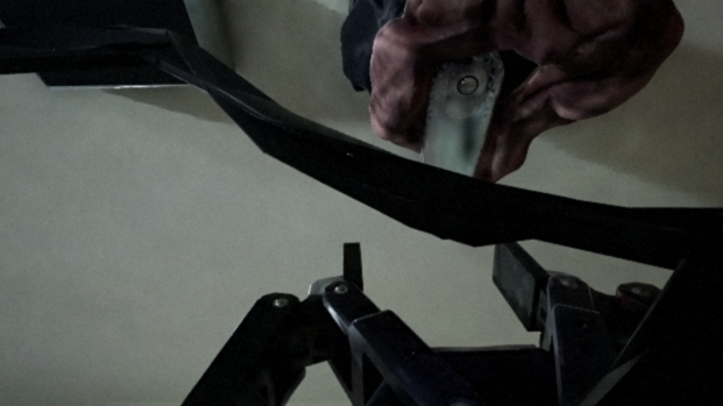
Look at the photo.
* **lens-to-point at (248, 28) distance (inches):** 7.4
* **the mauve scrunchie near (633, 35) z-depth (inches):** 4.3
* **depth to the point at (364, 236) (inches):** 12.3
* **deeper object, the point at (156, 269) vs the point at (683, 119):** point at (156, 269)
